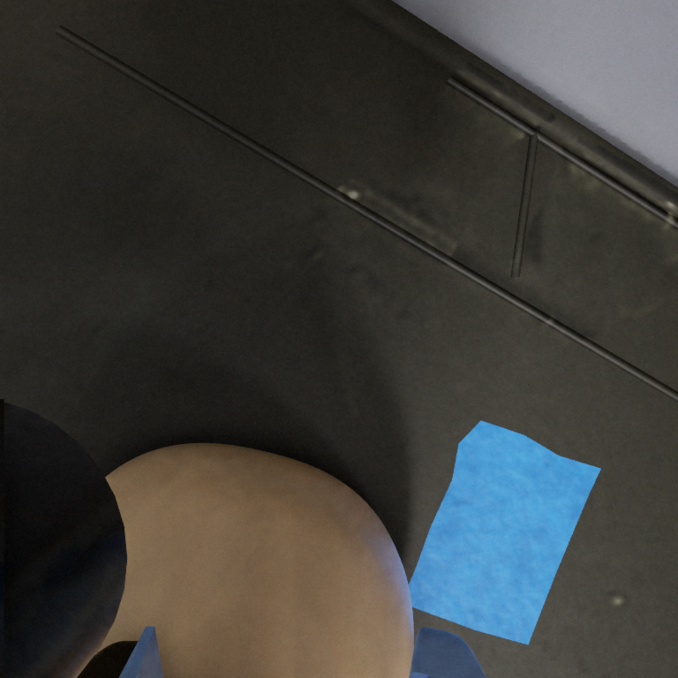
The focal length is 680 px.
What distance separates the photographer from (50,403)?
0.157m

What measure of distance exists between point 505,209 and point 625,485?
76mm

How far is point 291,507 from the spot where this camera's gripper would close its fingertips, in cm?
4.1

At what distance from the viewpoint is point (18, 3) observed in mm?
152

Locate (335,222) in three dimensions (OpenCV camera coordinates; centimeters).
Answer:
(-0.1, -2.8, 16.1)

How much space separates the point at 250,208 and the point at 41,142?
0.048m

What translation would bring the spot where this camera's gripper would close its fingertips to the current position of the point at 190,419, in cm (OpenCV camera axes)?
(-2.7, -2.0, 7.2)

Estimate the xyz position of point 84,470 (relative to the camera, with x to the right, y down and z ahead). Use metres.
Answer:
(-0.011, 0.005, 0.028)

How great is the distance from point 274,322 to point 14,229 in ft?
0.204

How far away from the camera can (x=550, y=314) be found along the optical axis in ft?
0.551

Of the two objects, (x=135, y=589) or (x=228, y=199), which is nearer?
(x=135, y=589)

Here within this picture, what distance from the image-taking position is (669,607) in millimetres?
176

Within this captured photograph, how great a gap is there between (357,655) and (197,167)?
108 mm

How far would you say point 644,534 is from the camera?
174mm

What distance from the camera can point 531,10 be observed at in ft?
0.546

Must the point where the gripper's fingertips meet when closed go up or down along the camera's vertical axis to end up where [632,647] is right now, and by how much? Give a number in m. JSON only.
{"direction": "down", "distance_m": 0.040}

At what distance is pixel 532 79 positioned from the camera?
0.167 m

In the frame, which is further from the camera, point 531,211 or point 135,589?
point 531,211

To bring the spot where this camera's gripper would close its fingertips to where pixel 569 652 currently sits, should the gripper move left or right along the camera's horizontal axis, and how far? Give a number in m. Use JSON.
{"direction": "right", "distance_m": 0.067}

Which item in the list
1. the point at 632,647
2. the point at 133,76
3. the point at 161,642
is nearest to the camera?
the point at 161,642

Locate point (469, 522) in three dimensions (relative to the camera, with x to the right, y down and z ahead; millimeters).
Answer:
(32, 45, 169)

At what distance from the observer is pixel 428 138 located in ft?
0.533

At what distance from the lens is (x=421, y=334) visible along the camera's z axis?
0.541 feet

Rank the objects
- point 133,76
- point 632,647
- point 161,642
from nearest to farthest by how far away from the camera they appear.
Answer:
point 161,642 < point 133,76 < point 632,647

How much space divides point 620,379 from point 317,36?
111 millimetres

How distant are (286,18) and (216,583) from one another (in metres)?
0.123
